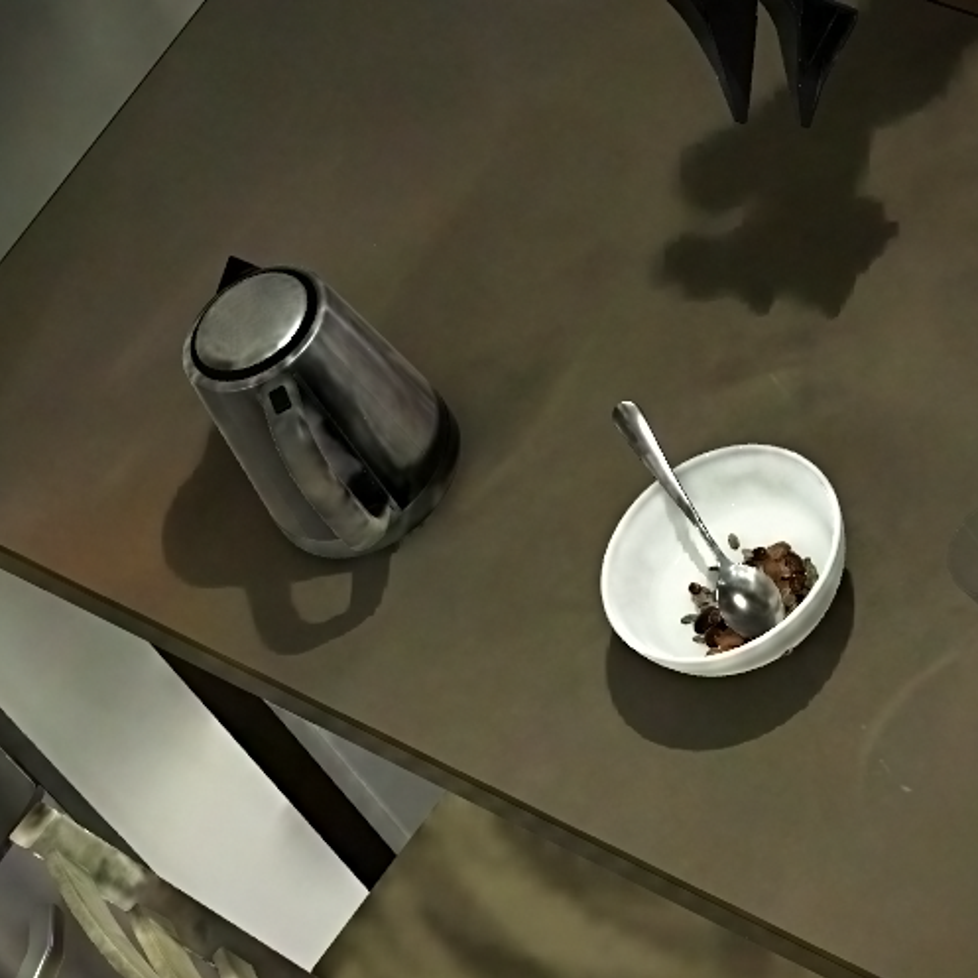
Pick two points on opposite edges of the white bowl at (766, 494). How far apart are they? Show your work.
Physical size ≈ 16.1 cm
Edges: (638, 651), (819, 470)
Size in pixels = √((819 - 638)² + (651 - 470)²) = 256 px
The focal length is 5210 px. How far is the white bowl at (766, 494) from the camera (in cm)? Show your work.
Distance = focal length × physical size / size in pixels = 5210 × 16.1 / 256 = 327.7 cm
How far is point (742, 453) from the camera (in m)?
3.31
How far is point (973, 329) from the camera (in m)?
3.38
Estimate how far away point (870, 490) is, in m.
3.34
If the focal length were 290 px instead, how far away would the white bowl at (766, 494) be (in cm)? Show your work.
Distance = focal length × physical size / size in pixels = 290 × 16.1 / 256 = 18.2 cm
